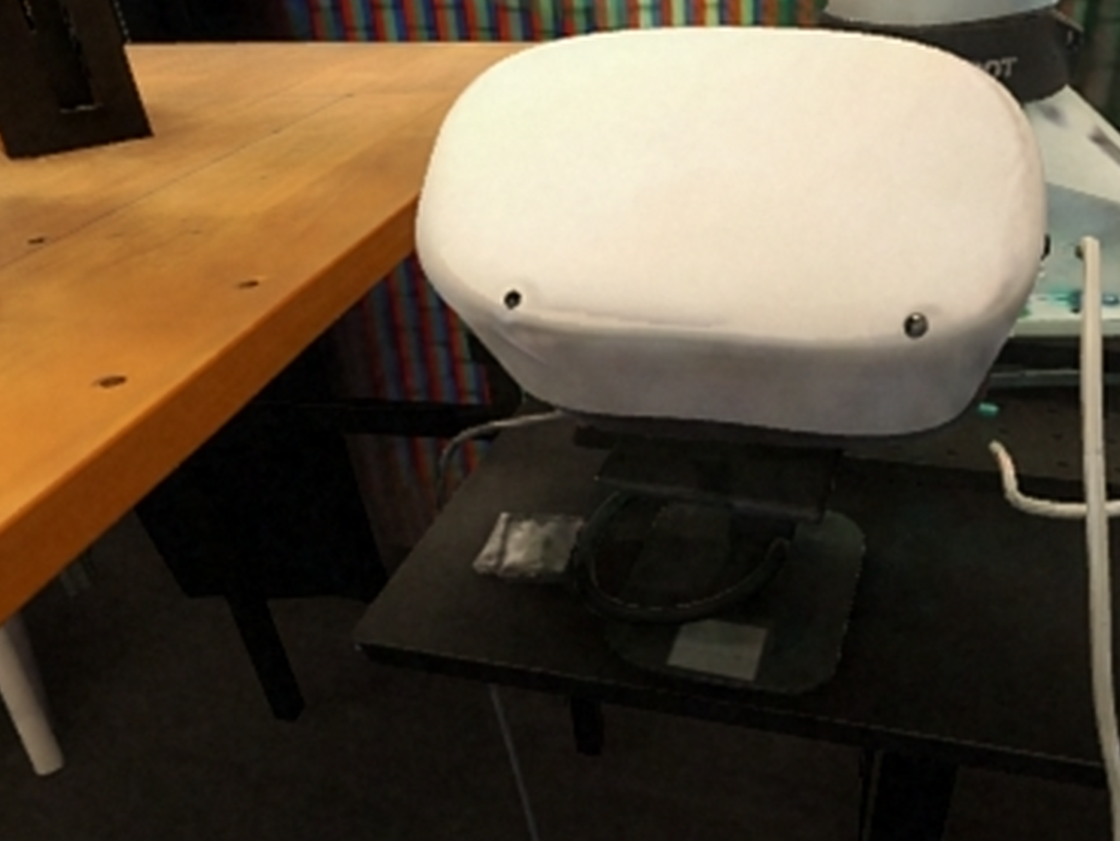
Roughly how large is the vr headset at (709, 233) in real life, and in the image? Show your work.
Physical span ≈ 15.6 cm
Opposite edges: (416, 220), (1043, 249)
Apparent span = √((1043 − 416)² + (249 − 220)²) = 628 px
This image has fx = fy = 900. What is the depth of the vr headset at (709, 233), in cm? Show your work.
Depth = focal length × physical span / apparent span = 900 × 15.6 / 628 = 22.4 cm
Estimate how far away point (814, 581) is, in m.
0.374
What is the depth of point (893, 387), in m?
0.229
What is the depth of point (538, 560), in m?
0.388
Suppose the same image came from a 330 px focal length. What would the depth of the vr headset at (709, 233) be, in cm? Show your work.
Depth = focal length × physical span / apparent span = 330 × 15.6 / 628 = 8.2 cm
